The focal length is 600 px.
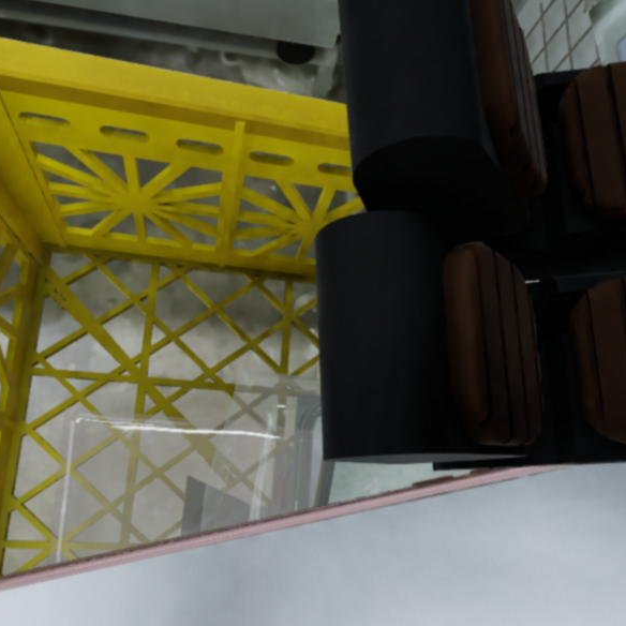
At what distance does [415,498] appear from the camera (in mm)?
143

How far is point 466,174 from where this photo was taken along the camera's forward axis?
0.052m

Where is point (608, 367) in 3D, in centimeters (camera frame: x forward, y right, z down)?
(6.0, 3.1, 0.6)

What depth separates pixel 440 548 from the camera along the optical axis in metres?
0.136

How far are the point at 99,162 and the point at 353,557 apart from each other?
6.42 inches

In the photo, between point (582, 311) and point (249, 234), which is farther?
point (249, 234)

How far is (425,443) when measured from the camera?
0.043 m

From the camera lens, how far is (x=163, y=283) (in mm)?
284

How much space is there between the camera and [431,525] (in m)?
0.137

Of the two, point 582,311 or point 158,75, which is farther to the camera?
point 158,75

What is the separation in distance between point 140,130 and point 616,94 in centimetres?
16.2

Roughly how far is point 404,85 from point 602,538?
0.456 ft

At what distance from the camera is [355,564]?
0.132 meters

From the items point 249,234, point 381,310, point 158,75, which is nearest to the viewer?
point 381,310

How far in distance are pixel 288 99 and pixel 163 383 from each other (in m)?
0.138

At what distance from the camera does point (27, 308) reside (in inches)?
10.30

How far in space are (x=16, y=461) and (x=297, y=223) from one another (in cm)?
15.3

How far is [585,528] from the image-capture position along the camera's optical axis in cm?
14.4

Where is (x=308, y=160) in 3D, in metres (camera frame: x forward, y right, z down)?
(0.208, -0.001, -0.051)

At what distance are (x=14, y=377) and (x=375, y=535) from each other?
0.596 feet

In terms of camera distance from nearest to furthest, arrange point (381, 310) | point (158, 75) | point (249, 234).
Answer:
1. point (381, 310)
2. point (158, 75)
3. point (249, 234)

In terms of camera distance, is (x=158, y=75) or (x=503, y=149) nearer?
(x=503, y=149)

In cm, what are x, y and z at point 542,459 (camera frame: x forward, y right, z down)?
(6.4, 2.5, 1.6)
